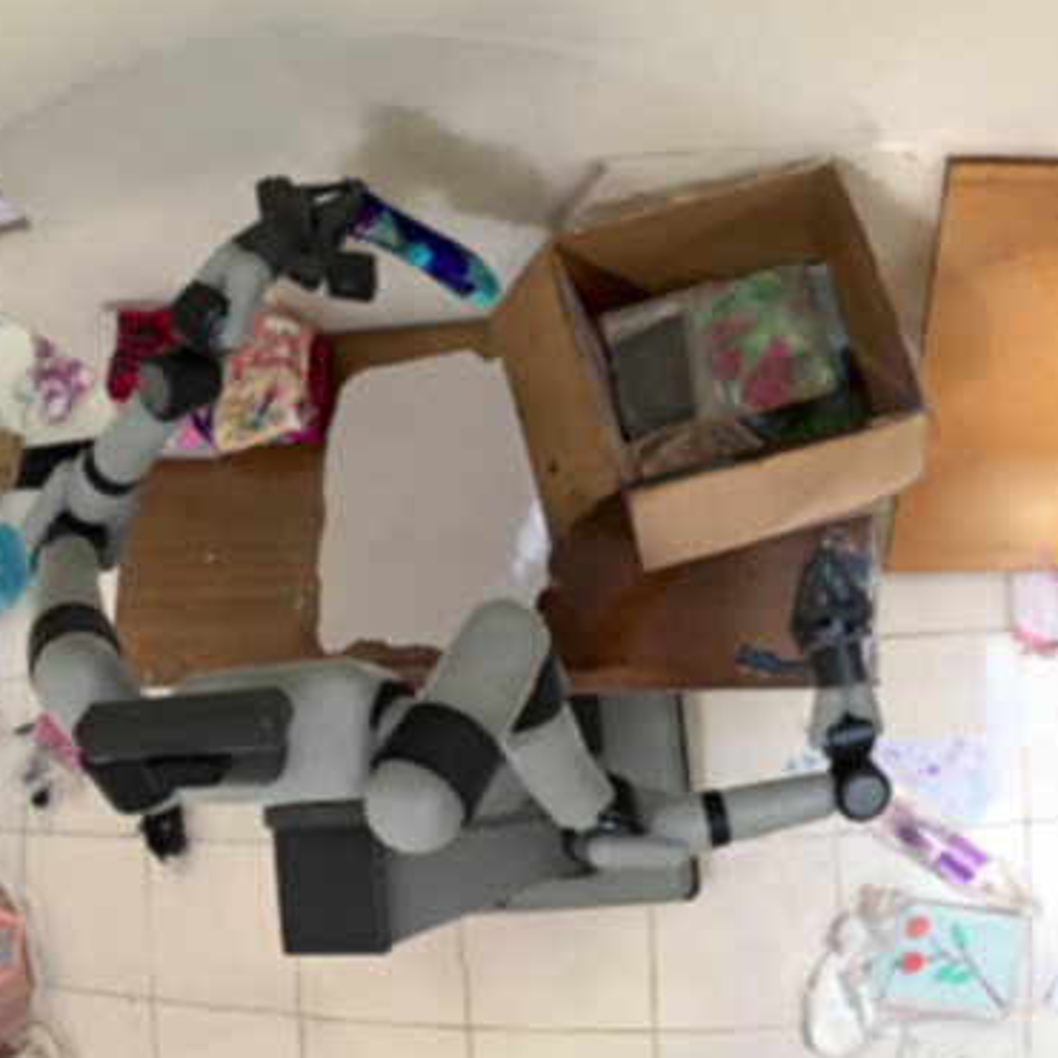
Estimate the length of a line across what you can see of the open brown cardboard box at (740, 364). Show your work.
Actual size ≈ 44.3 cm
Opposite edges: (520, 424), (900, 321)
Apparent size = √((900 - 520)² + (424 - 321)²) = 394 px
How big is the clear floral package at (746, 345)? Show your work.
Actual size ≈ 16.6 cm
Opposite edges: (689, 359), (820, 327)
Apparent size = √((820 - 689)² + (359 - 327)²) = 135 px
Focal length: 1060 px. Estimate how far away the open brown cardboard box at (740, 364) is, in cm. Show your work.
Distance from the camera = focal length · actual size / apparent size = 1060 · 44.3 / 394 = 119.2 cm
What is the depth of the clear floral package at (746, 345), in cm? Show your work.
Distance from the camera = focal length · actual size / apparent size = 1060 · 16.6 / 135 = 130.3 cm
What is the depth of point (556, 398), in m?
1.148
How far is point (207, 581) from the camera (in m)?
1.575
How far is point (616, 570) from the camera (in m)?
1.477
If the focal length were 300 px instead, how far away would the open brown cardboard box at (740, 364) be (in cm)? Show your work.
Distance from the camera = focal length · actual size / apparent size = 300 · 44.3 / 394 = 33.7 cm
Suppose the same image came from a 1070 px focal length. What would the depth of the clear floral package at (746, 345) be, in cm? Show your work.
Distance from the camera = focal length · actual size / apparent size = 1070 · 16.6 / 135 = 131.6 cm
